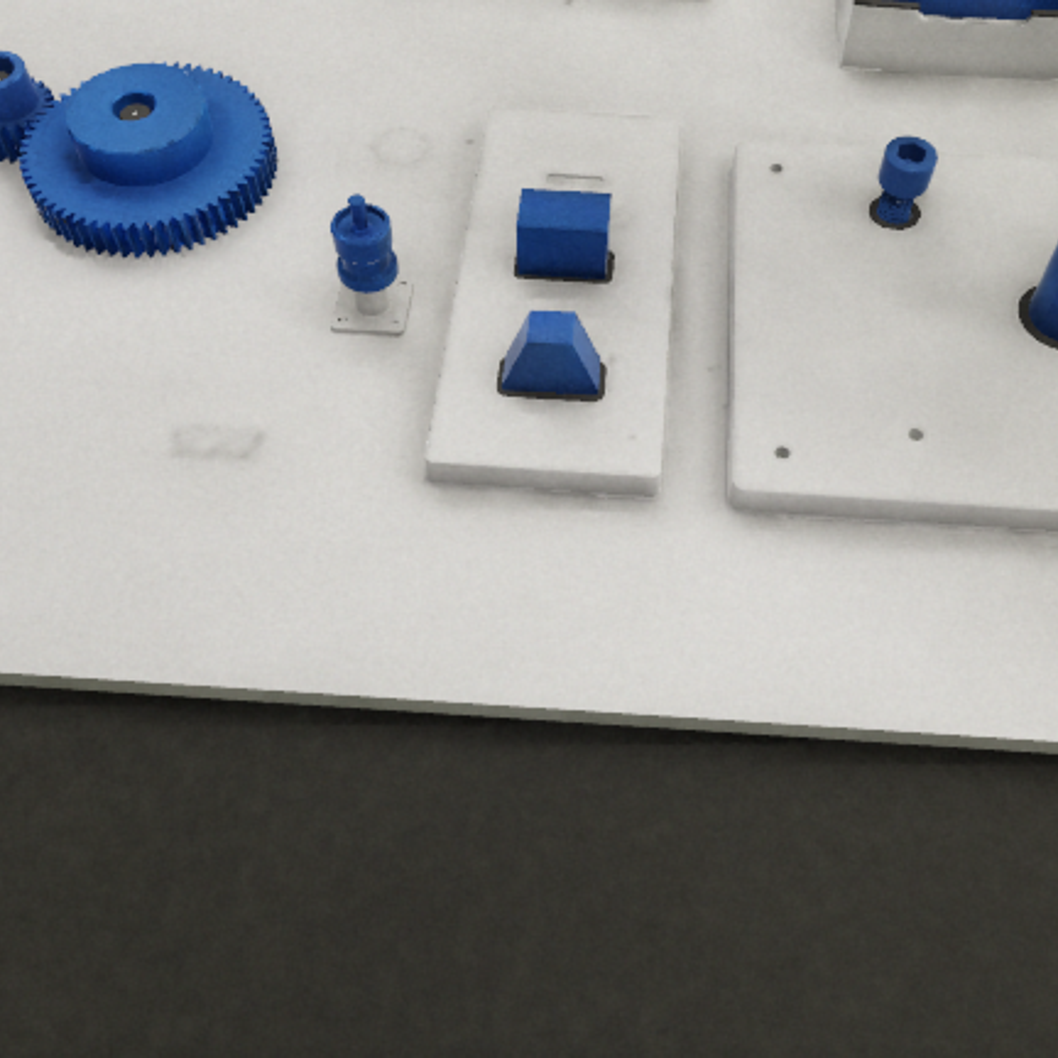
- the blue tapered block at (554,358), width
Use cm.
= 2.0
- From this photo, how wide is the blue irregular block at (571,224), in cm?
= 2.1
- Set the gripper width for the large blue gear at (77,175): how wide is it, in cm?
= 6.2
- When you look at this photo, can you tell me which of the two, the blue tapered block at (554,358) or the small blue gear at (3,128), is positioned farther away from the camera that took it?
= small blue gear
